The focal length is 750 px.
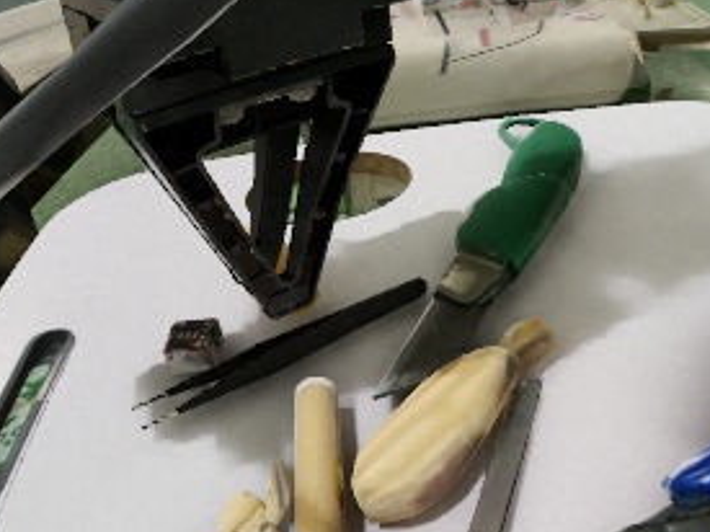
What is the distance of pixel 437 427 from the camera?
0.181 meters

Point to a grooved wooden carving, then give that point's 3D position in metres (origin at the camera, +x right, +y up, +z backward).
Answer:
(450,396), at (0.024, -0.034, -0.190)

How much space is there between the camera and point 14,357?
0.265 m

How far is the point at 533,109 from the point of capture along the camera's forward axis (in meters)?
0.499

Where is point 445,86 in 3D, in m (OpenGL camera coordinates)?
(0.066, 0.133, -0.541)

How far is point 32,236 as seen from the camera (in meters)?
0.448

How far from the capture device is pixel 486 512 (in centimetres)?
16.8

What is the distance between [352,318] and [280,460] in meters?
0.064

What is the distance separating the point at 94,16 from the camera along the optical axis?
16.0 cm

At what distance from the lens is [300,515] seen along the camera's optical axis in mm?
168

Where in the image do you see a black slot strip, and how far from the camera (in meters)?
(1, 435), 0.226 meters

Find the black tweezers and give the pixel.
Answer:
(277,347)

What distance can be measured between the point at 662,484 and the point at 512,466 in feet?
0.124

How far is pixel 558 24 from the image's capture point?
0.671 m

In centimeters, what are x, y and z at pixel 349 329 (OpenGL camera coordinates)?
(-0.2, -2.1, -24.6)

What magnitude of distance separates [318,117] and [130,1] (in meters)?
0.147
